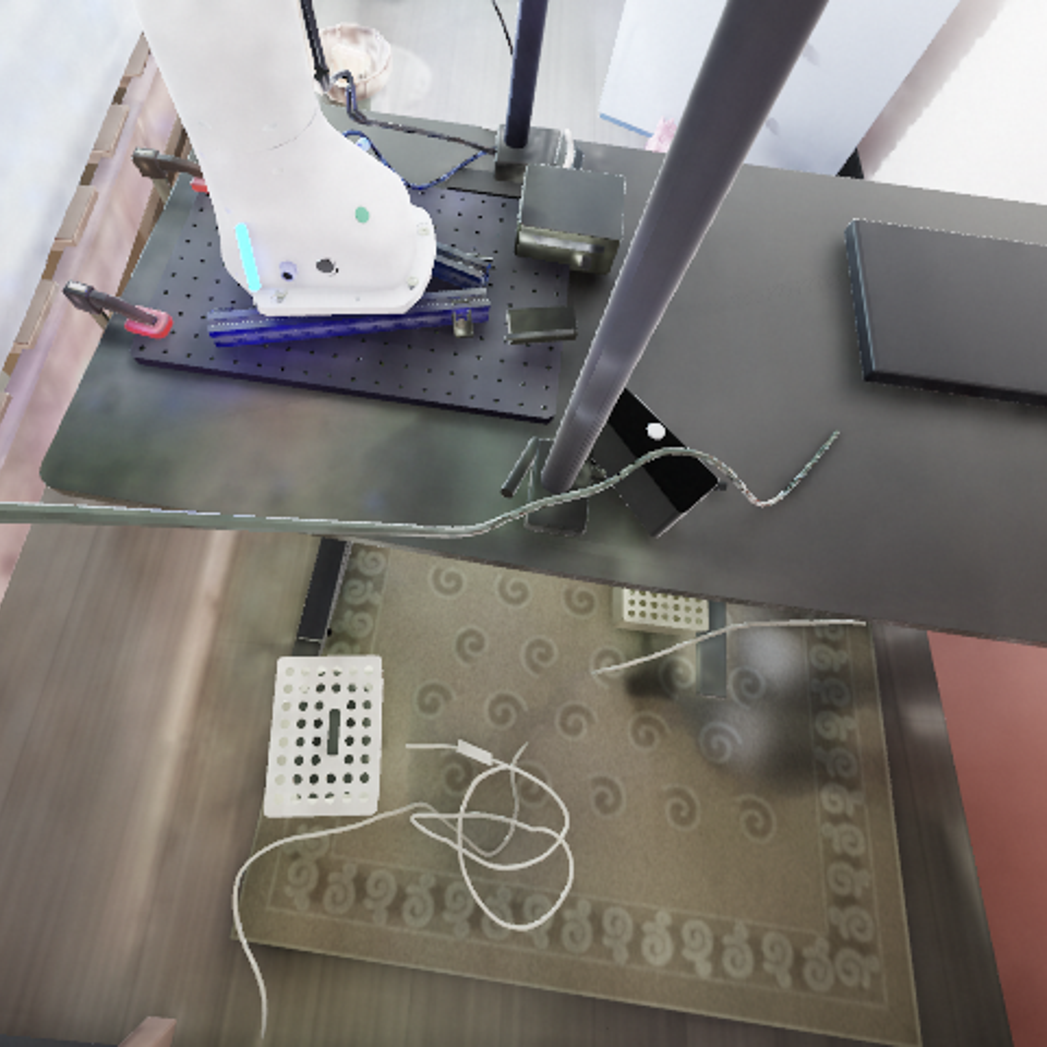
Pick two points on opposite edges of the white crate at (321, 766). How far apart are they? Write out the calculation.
Physical size ≈ 22.5 cm
Edges: (270, 735), (381, 739)
Size in the image = √((381 − 270)² + (739 − 735)²) = 111 px
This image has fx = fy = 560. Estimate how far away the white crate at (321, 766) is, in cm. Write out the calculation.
Distance = focal length × physical size ÷ size in the image = 560 × 22.5 ÷ 111 = 113.5 cm
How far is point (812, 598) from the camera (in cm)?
53.2
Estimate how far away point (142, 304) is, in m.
0.627
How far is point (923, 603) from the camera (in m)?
0.535
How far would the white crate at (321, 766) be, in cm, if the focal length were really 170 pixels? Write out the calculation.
Distance = focal length × physical size ÷ size in the image = 170 × 22.5 ÷ 111 = 34.5 cm
